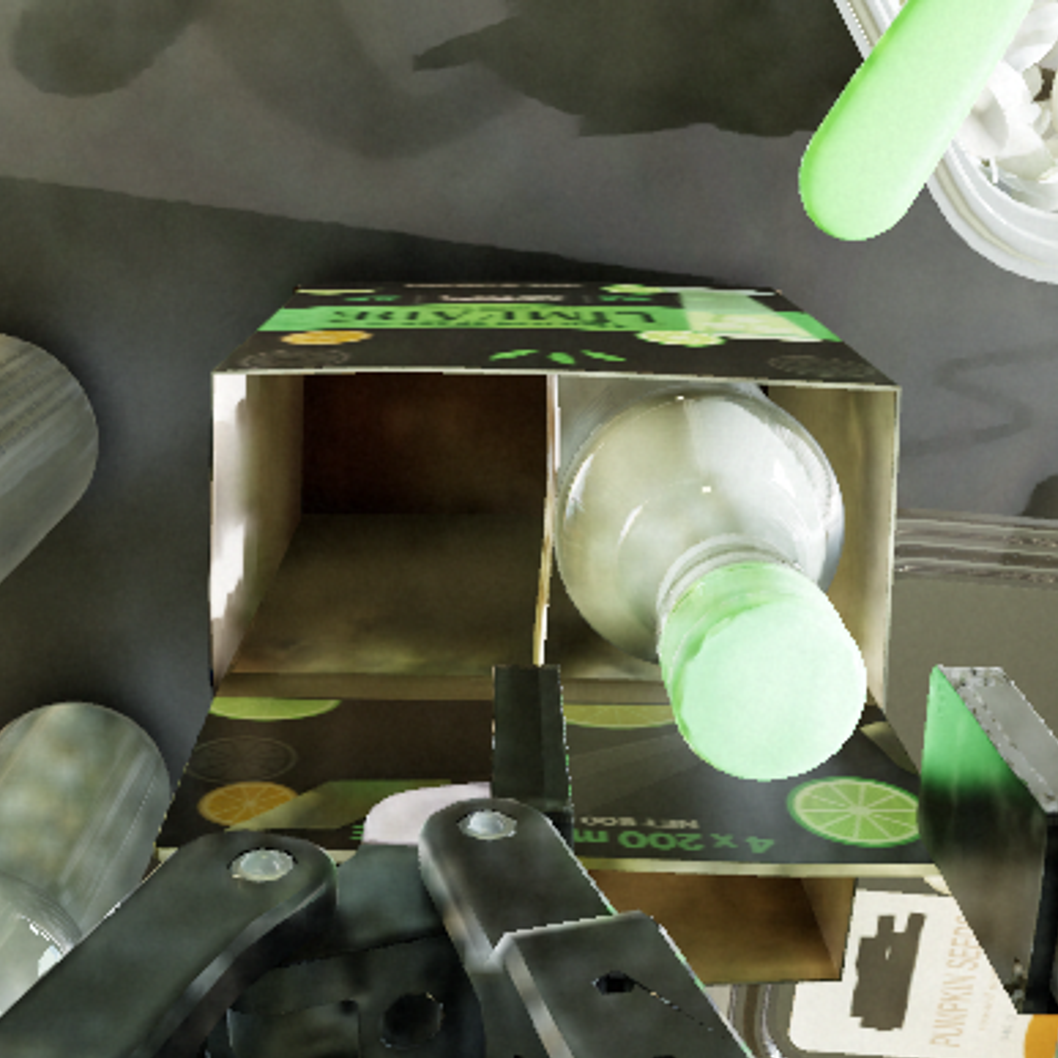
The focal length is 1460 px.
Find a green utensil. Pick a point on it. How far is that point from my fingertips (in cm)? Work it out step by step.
Where the fingertips would meet: pixel (734, 733), depth ≈ 17.2 cm
Green utensil: pixel (936, 86), depth ≈ 25.2 cm
Ahead = object depth - fingertip depth = 25.2 - 17.2 = 8.0 cm
Right of the fingertips ≈ 4.6 cm
Down from the fingertips ≈ -10.4 cm
Total distance = √(ahead² + right² + down²) = √(8.0² + 4.6² + (-10.4)²) = 13.9 cm
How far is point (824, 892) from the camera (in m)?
0.28
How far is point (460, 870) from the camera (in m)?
0.12
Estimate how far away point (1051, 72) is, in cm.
30.0
